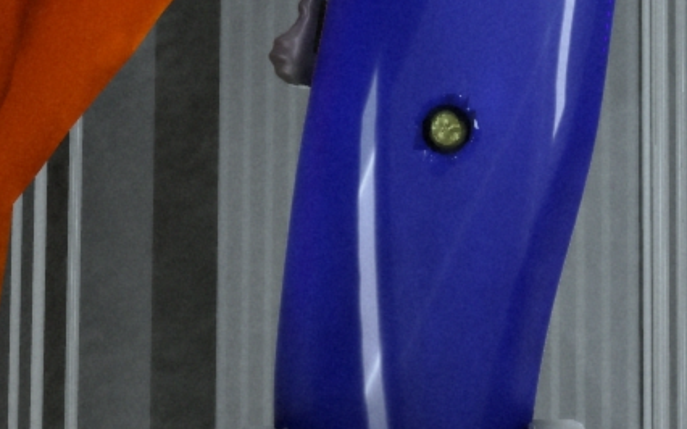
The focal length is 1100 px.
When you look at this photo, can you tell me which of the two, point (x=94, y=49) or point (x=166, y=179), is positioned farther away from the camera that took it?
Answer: point (x=166, y=179)
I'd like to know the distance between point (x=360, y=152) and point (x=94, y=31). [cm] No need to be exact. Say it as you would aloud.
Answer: three centimetres
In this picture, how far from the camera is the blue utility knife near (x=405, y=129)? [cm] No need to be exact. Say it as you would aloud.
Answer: twelve centimetres
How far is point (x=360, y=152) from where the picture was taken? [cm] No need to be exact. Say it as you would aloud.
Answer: twelve centimetres
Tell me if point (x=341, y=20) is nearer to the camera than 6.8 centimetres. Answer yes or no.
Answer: no
